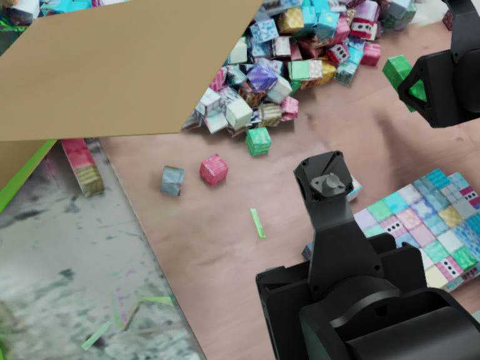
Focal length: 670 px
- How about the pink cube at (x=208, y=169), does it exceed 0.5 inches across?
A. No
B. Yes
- B. Yes
